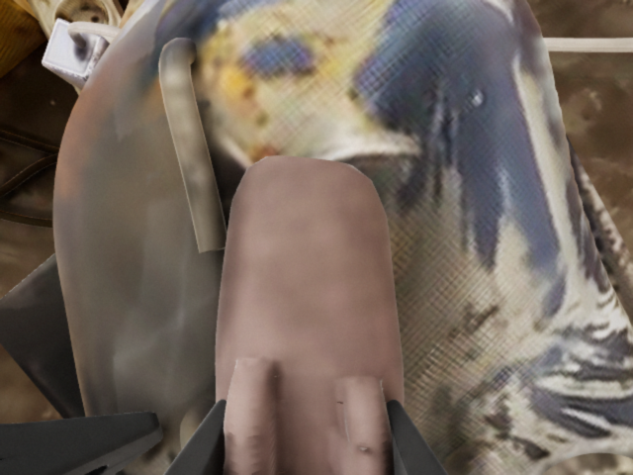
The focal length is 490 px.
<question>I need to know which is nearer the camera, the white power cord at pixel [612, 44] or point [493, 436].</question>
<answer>point [493, 436]</answer>
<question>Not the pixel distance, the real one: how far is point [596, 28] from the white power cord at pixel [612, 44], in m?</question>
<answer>0.266</answer>
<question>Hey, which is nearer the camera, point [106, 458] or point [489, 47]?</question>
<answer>point [106, 458]</answer>
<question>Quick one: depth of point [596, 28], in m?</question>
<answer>0.483</answer>
